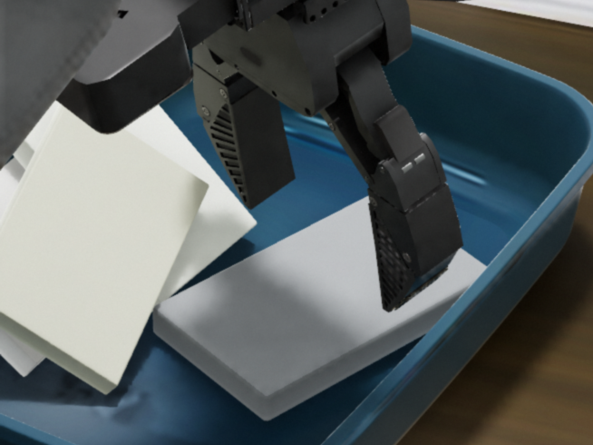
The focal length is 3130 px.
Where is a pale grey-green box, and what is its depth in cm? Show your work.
Position in the image: (101, 227)
Edge pixels: (4, 210), (163, 284)
Apparent span = sqrt((163 - 4)^2 + (284 - 210)^2) = 175 px
Actual span: about 7.9 cm
Depth = focal length * actual span / apparent span = 3130 * 7.9 / 175 = 141.3 cm
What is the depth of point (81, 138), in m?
1.390
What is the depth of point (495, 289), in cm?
136.7
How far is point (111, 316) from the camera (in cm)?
136.1
